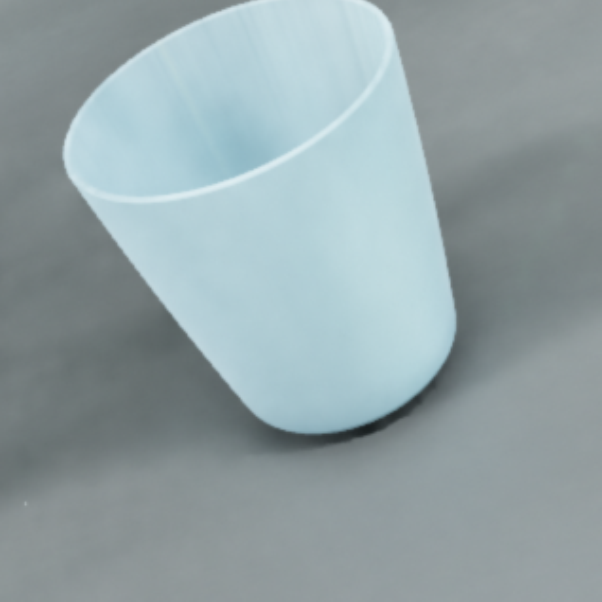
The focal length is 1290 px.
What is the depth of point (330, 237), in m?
0.259
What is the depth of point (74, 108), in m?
0.485
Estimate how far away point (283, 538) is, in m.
0.286
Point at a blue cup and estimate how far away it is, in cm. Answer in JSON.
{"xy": [296, 175], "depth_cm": 24.7}
